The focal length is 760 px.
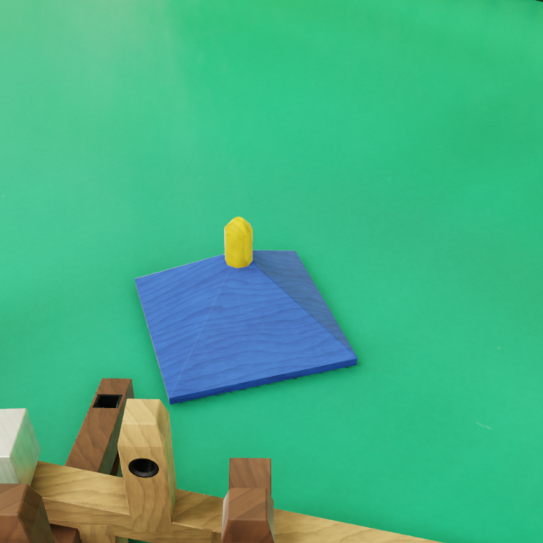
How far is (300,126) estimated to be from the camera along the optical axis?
1.950 feet

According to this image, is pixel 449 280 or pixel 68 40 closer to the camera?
pixel 449 280

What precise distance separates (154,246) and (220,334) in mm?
116

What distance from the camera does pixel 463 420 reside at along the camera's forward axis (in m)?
0.357

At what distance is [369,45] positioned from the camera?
0.728m

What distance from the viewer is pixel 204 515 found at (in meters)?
0.253

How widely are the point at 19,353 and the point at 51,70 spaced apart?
14.48 inches

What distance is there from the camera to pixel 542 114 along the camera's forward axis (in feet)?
2.019

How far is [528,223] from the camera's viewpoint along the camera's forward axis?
0.490 m

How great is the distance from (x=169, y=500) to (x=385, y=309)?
8.30 inches

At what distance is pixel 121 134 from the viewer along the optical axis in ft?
1.904

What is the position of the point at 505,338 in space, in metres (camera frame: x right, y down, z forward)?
(0.123, 0.035, 0.403)

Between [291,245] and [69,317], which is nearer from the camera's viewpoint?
[69,317]

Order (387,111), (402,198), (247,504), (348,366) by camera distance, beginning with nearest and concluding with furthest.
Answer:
1. (247,504)
2. (348,366)
3. (402,198)
4. (387,111)

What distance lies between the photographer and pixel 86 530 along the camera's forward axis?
0.819 ft

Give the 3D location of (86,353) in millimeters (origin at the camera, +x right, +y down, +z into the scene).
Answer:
(-95, 42, 388)

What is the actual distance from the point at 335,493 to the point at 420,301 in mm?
141
